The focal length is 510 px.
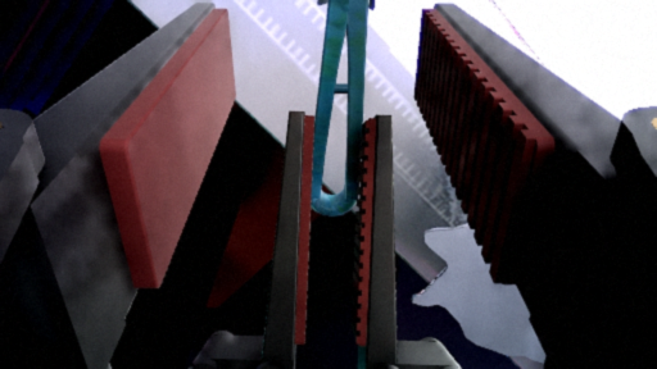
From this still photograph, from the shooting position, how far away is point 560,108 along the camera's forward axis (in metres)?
0.061

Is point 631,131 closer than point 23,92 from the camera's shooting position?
Yes

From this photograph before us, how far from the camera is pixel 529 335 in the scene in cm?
31.3

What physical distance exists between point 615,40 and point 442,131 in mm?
201

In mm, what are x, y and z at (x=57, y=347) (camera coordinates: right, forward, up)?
(-26, 49, -16)

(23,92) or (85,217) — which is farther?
(23,92)

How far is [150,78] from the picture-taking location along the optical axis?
0.072 m

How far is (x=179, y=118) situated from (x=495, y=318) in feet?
0.914

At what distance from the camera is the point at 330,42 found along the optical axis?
15.2 centimetres

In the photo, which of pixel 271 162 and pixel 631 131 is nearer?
pixel 631 131

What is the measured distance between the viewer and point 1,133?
0.141 ft

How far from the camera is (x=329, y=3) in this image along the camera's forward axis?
14.7 centimetres

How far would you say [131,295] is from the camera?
2.52 inches

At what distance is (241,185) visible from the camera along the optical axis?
3.227 ft

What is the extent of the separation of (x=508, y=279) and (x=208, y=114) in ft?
0.195

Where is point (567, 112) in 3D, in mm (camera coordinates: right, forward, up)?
(28, 60, 9)

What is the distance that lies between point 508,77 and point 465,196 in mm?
20
